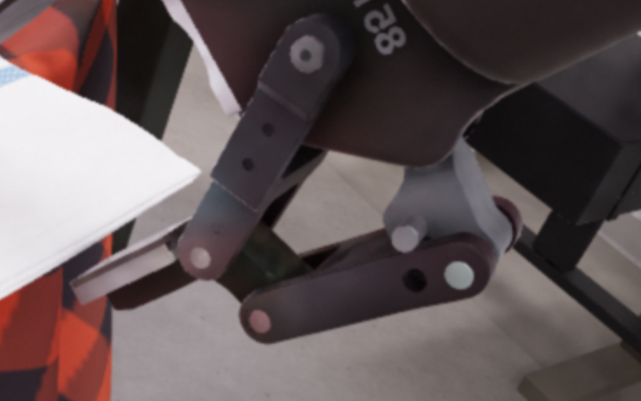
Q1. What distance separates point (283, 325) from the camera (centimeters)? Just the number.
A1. 20.4

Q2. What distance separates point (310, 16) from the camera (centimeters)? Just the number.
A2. 17.3

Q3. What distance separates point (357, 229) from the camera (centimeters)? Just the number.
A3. 184.5

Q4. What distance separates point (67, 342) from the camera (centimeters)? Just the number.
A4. 52.7

